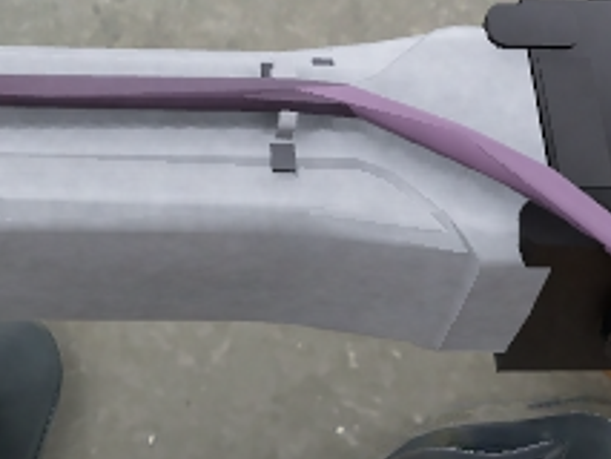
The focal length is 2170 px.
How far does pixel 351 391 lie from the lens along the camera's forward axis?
0.921 m

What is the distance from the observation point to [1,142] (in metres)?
0.450

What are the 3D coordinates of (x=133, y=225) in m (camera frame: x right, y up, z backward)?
(-0.036, 0.001, -0.453)

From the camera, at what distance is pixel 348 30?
1.019 meters

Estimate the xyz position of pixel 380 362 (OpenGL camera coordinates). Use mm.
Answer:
(32, -57, -930)

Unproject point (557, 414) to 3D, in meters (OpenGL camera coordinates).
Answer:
(0.105, -0.077, -0.901)

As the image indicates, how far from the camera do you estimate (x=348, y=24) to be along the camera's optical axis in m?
1.021

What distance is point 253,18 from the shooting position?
3.330ft

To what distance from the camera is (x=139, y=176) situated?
0.454 m

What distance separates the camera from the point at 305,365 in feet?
3.032

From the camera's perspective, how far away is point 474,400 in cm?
92.8

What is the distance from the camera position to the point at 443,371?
0.933 meters
